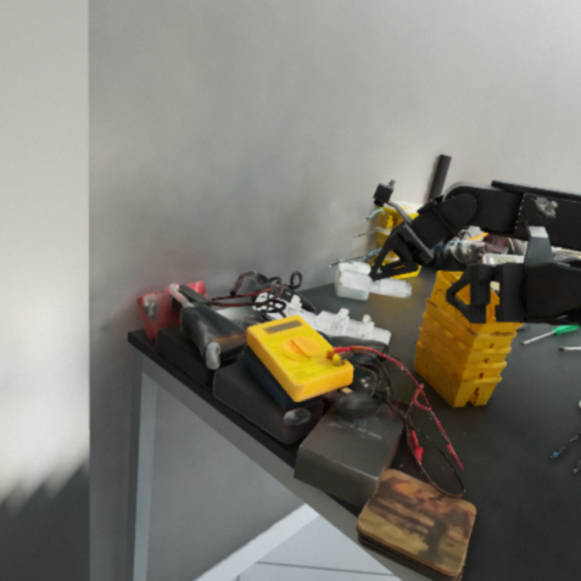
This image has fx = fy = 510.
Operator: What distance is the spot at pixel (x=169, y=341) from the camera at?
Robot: The spot at pixel (x=169, y=341) is at a depth of 64.8 cm.
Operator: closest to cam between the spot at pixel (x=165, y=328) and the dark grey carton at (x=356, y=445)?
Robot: Of the dark grey carton at (x=356, y=445) and the spot at pixel (x=165, y=328), the one nearer the lens is the dark grey carton at (x=356, y=445).
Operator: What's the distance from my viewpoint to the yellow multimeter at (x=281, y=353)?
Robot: The camera sees the yellow multimeter at (x=281, y=353) at a depth of 54.2 cm.
